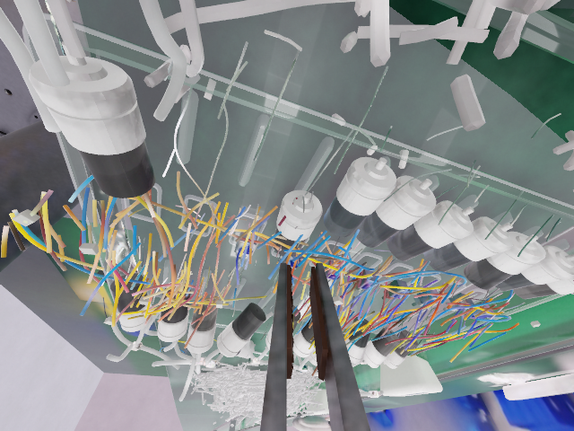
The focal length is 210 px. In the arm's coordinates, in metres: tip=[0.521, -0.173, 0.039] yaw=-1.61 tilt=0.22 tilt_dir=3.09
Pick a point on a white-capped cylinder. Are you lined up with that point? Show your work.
White-capped cylinder: pixel (349, 199)
Spot straight below the gripper: (300, 265)
Offset right in the image ≈ 0.027 m
Offset up in the image ≈ 0.041 m
Image right, in the arm's axes = (cos(yaw), sin(yaw)) = (cos(-1.61), sin(-1.61)) = (-0.039, -0.999)
Image up, in the arm's axes = (-sin(yaw), cos(yaw)) = (0.999, -0.039)
Move = offset right × image right + offset up × image up = 0.027 × (-0.039, -0.999) + 0.041 × (0.999, -0.039) = (0.040, -0.029) m
New position = tip + move = (0.521, -0.173) + (0.040, -0.029) = (0.561, -0.202) m
Length of the move = √(0.040² + (-0.029)²) = 0.049 m
Lined up (within 0.02 m)? 0.049 ≥ 0.02, so no
